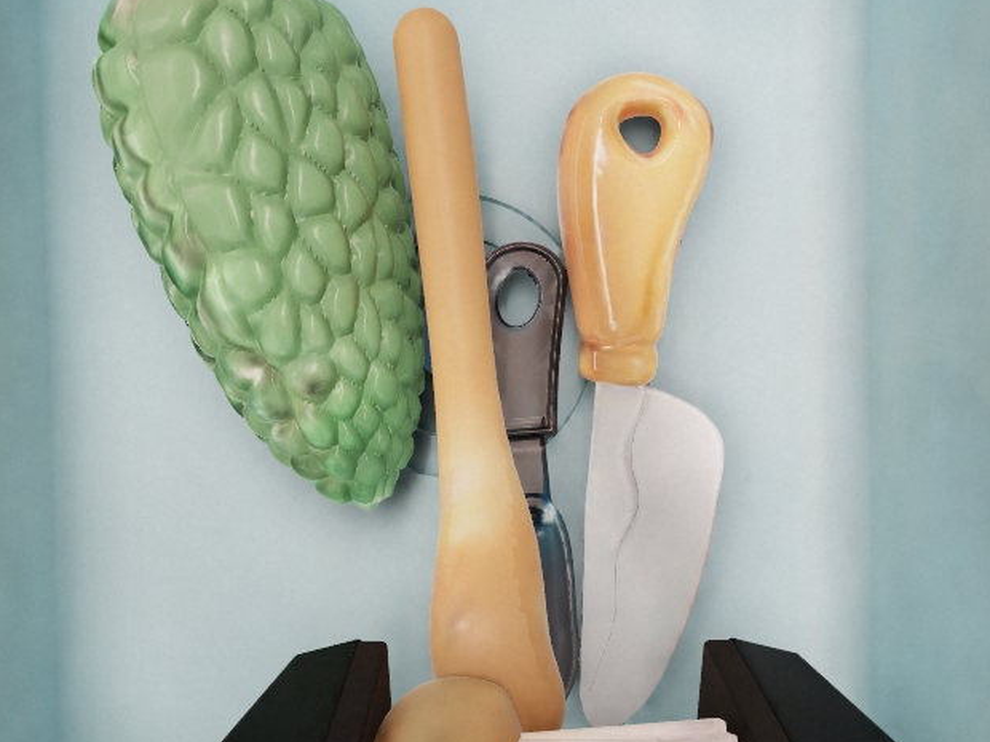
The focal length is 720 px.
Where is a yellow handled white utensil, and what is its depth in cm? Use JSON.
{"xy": [625, 653], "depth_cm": 14.8}
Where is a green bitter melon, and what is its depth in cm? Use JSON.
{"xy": [280, 252], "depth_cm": 10.8}
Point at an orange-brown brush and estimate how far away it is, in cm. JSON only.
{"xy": [498, 726], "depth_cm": 7.5}
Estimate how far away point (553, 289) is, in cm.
14.3
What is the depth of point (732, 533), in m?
0.150
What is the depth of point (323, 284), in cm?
11.1
